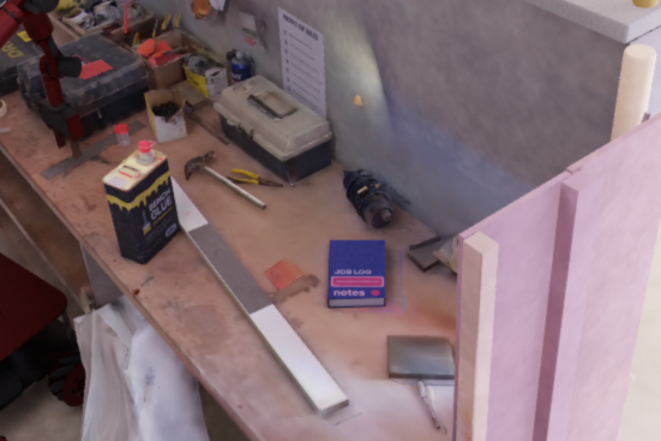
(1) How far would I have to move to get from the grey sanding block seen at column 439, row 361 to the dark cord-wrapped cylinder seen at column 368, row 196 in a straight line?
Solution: 0.53 metres
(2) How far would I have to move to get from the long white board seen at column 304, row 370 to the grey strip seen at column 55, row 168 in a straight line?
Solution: 1.13 metres
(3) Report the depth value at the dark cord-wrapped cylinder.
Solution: 2.39 metres
